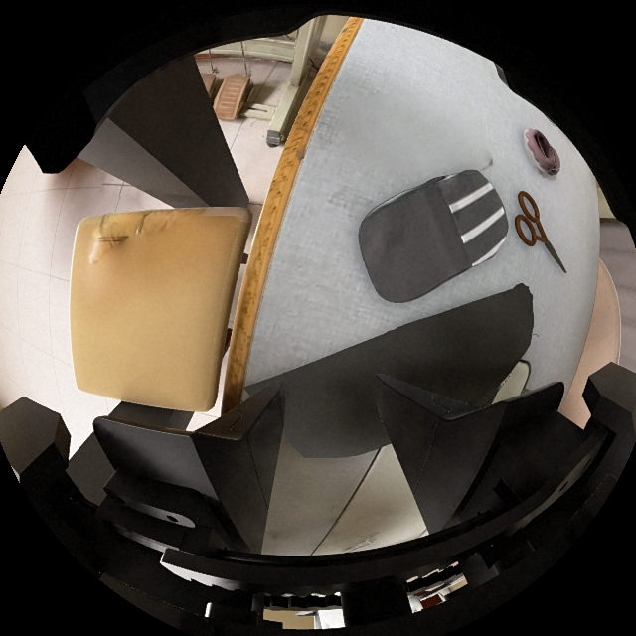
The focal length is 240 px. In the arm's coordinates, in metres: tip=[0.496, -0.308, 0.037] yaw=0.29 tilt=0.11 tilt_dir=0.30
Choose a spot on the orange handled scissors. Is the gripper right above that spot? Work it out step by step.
Orange handled scissors: at (530, 219)
Going straight down, the gripper lands at: (316, 357)
Gap right in the image ≈ 0.214 m
Gap up in the image ≈ 0.112 m
Image right, in the arm's axes = (cos(yaw), sin(yaw)) = (cos(0.29), sin(0.29)) = (0.958, 0.286)
Image up, in the arm's axes = (-sin(yaw), cos(yaw)) = (-0.286, 0.958)
Move = gap right × image right + gap up × image up = 0.214 × (0.958, 0.286) + 0.112 × (-0.286, 0.958) = (0.173, 0.168) m
Goal = tip + move = (0.496, -0.308) + (0.173, 0.168) = (0.669, -0.140) m
Distance to move = √(0.173² + 0.168²) = 0.241 m
Lined up (within 0.02 m)? 0.241 ≥ 0.02, so no
